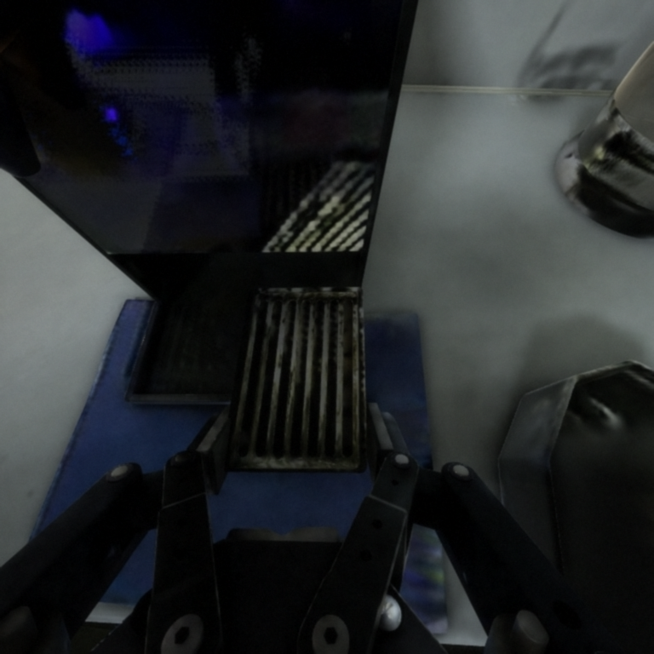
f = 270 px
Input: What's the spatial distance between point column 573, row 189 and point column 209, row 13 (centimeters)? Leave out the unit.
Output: 37.1
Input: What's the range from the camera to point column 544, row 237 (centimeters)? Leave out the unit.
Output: 27.9
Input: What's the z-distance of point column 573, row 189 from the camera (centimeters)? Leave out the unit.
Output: 29.2
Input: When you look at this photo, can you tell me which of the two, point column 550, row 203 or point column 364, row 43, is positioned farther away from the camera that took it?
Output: point column 550, row 203
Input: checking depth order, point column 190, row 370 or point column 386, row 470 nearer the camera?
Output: point column 386, row 470
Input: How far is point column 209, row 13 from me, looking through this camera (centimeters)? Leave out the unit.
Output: 7.5
